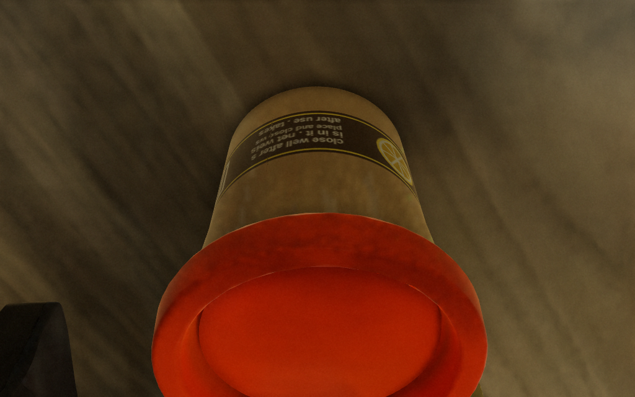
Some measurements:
Before grasping point column 568, row 90, what lateral and vertical alignment move is needed? No need to be exact. Spell it out.

Right two inches, up one inch.

Before grasping point column 125, row 100, what lateral and vertical alignment move is needed? No need to be exact. Spell it out.

Left two inches, up one inch.

With a tolerance of 2 inches, is the gripper pointed at point column 257, row 154?

Yes.

